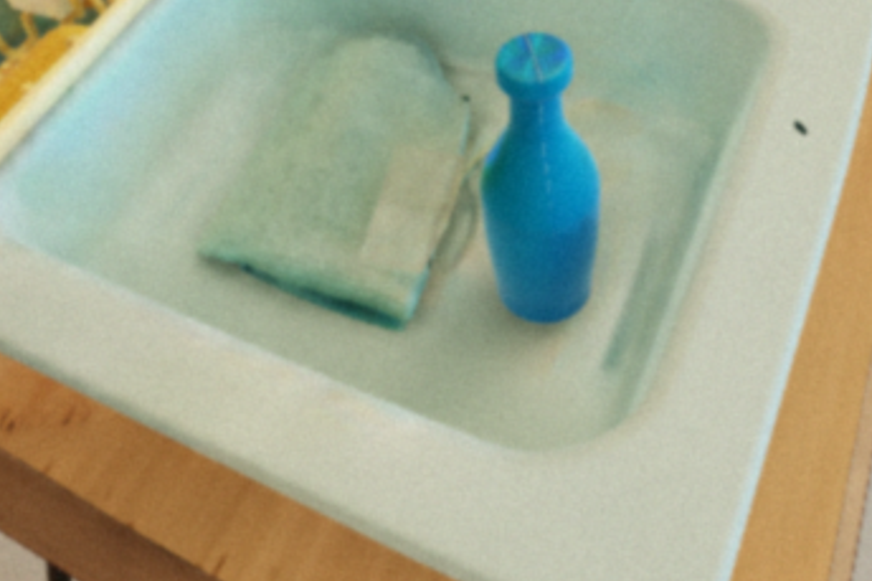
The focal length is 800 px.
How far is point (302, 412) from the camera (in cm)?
18.8
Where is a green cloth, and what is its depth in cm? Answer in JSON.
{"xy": [351, 128], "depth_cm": 30.2}
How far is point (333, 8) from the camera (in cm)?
34.2
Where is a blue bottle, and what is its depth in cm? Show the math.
Pixel: (538, 244)
Edge pixels: (481, 209), (600, 209)
Size in pixels = 600 − 481 = 119 px
Physical size ≈ 3.2 cm
Depth = focal length × physical size / size in pixels = 800 × 3.2 / 119 = 21.5 cm
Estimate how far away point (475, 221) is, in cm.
28.5
